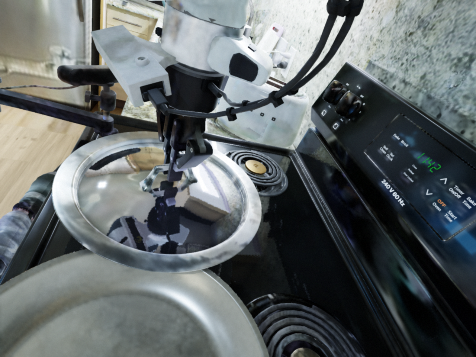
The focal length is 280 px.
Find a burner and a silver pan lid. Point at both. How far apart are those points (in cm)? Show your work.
Burner: pixel (256, 165), depth ≈ 71.6 cm
Silver pan lid: pixel (105, 179), depth ≈ 41.1 cm
Gap in the image plane ≈ 24.6 cm
Depth gap = 71.6 − 41.1 = 30.5 cm
Total distance = √(gap in the image plane² + depth gap²) = √(24.6² + 30.5²) = 39.2 cm
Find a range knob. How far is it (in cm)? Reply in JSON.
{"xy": [332, 93], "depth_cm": 68.0}
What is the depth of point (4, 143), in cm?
179.2
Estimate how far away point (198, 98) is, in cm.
32.3
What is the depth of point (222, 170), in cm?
53.0
